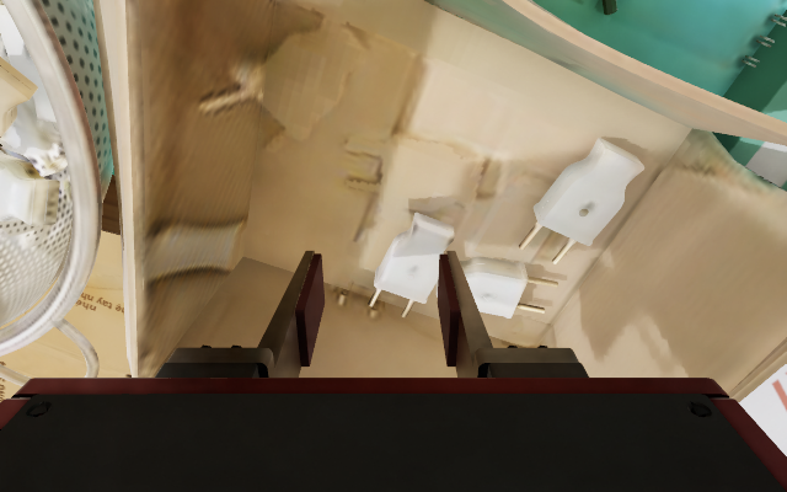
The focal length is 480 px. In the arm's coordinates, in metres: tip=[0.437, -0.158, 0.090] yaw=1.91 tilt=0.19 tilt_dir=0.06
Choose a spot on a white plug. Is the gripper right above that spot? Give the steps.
White plug: at (415, 257)
Where the gripper would land: (388, 213)
Error right in the image: about 0.014 m
Error up in the image: about -0.015 m
Image right, in the arm's axes = (cos(yaw), sin(yaw)) = (cos(1.91), sin(1.91)) = (-0.333, 0.943)
Image up, in the arm's axes = (-sin(yaw), cos(yaw)) = (-0.943, -0.333)
Move = error right * image right + error up * image up = 0.014 * (-0.333, 0.943) + (-0.015) * (-0.943, -0.333) = (0.009, 0.018) m
Target = tip + move = (0.437, -0.158) + (0.009, 0.018) = (0.446, -0.140) m
Distance to move = sqrt(0.009^2 + 0.018^2) = 0.02012 m
Lined up (within 0.02 m)? 0.02012 >= 0.02, so no
